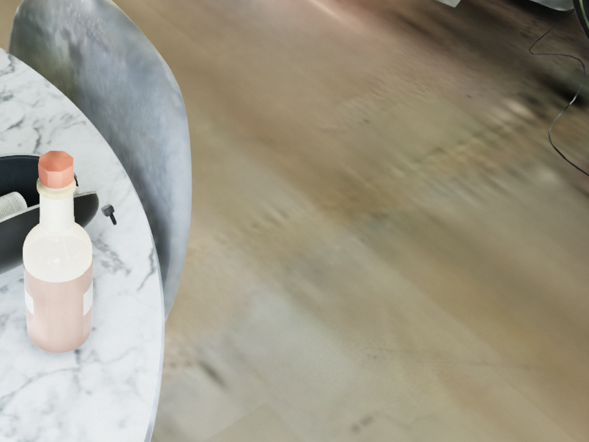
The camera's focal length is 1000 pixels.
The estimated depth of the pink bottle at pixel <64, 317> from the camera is 749 millimeters.
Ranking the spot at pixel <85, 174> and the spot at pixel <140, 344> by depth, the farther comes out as the spot at pixel <85, 174>.
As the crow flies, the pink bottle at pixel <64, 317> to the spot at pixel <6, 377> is 64 millimeters.
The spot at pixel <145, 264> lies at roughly 861 millimeters from the camera.
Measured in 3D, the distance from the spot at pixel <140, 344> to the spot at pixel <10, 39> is 564 millimeters.
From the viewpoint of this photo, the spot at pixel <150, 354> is 790 millimeters away.
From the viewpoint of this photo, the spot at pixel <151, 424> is 743 millimeters away.
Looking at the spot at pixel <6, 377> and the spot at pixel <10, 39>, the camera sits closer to the spot at pixel <6, 377>.
